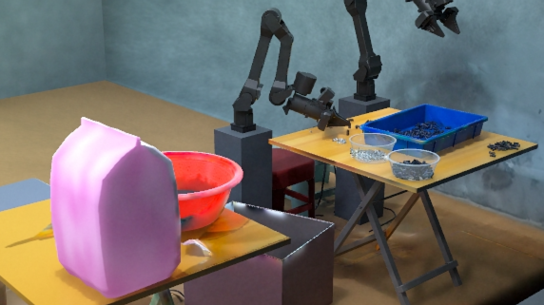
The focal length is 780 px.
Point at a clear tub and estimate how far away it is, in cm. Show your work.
Pixel: (420, 156)
Edges: (391, 165), (436, 165)
Apparent size = 436 - 391 = 45 px
Real size ≈ 12.2 cm
Depth = focal length × real size / apparent size = 780 × 12.2 / 45 = 211.5 cm
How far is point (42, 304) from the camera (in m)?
1.529
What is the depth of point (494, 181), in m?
3.185
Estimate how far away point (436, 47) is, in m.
3.254
